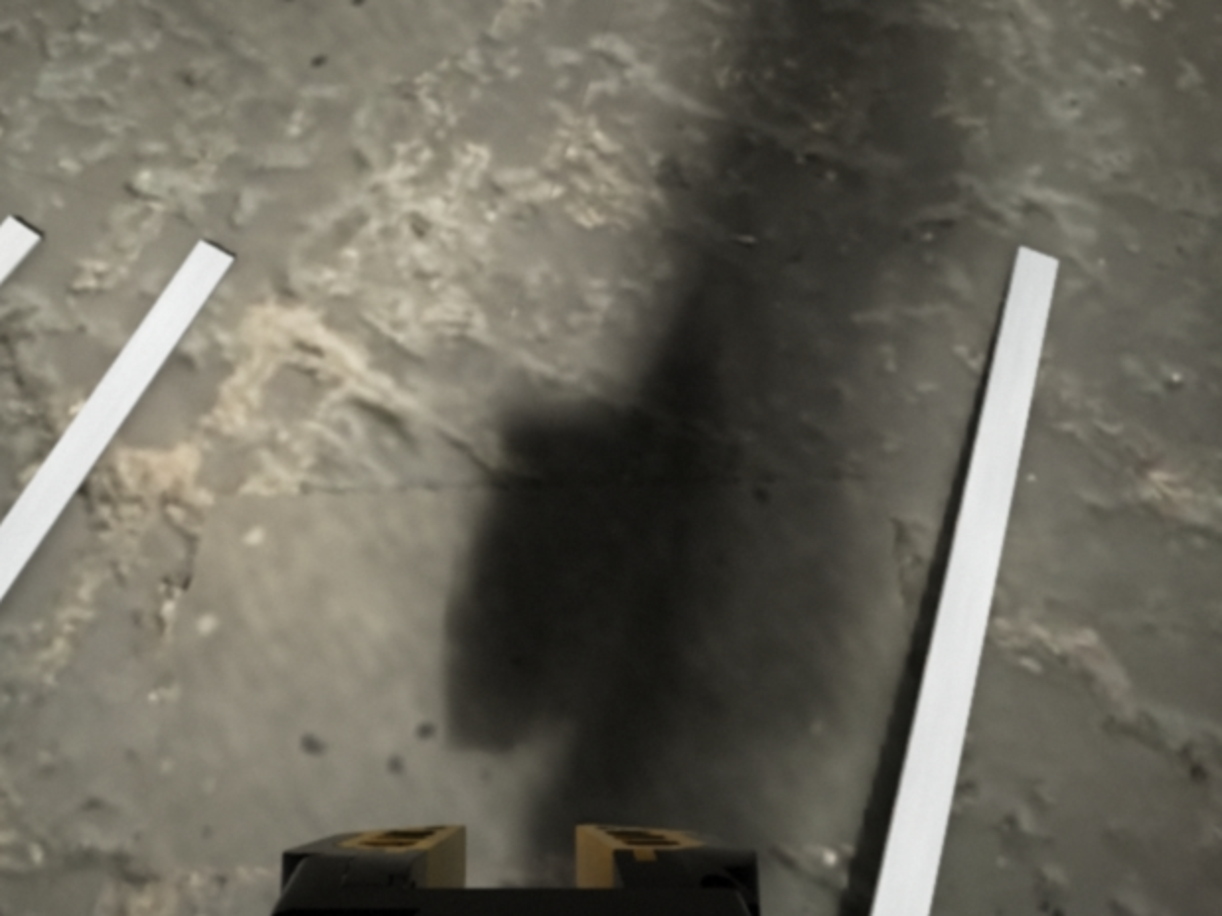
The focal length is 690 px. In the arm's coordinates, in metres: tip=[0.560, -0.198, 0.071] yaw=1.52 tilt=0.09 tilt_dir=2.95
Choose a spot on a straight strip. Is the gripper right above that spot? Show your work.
Straight strip: pixel (905, 875)
Where the gripper would land: (519, 809)
Gap right in the picture ~ 0.104 m
Gap up in the picture ~ -0.010 m
Picture right, in the arm's axes = (cos(yaw), sin(yaw)) = (cos(1.52), sin(1.52)) = (0.051, 0.999)
Picture up, in the arm's axes = (-sin(yaw), cos(yaw)) = (-0.999, 0.051)
Move = gap right * picture right + gap up * picture up = 0.104 * (0.051, 0.999) + (-0.010) * (-0.999, 0.051) = (0.015, 0.103) m
Target = tip + move = (0.560, -0.198) + (0.015, 0.103) = (0.575, -0.095) m
Distance to move = sqrt(0.015**2 + 0.103**2) = 0.104 m
Lined up (within 0.02 m)? 0.104 >= 0.02, so no
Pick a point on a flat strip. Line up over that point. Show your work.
Flat strip: pixel (196, 277)
Where the gripper would land: (519, 809)
Gap right in the picture ~ -0.113 m
Gap up in the picture ~ 0.165 m
Picture right, in the arm's axes = (cos(yaw), sin(yaw)) = (cos(1.52), sin(1.52)) = (0.051, 0.999)
Picture up, in the arm's axes = (-sin(yaw), cos(yaw)) = (-0.999, 0.051)
Move = gap right * picture right + gap up * picture up = -0.113 * (0.051, 0.999) + 0.165 * (-0.999, 0.051) = (-0.171, -0.104) m
Target = tip + move = (0.560, -0.198) + (-0.171, -0.104) = (0.389, -0.302) m
Distance to move = sqrt((-0.171)**2 + (-0.104)**2) = 0.200 m
Lined up already (within 0.02 m)? 0.200 >= 0.02, so no
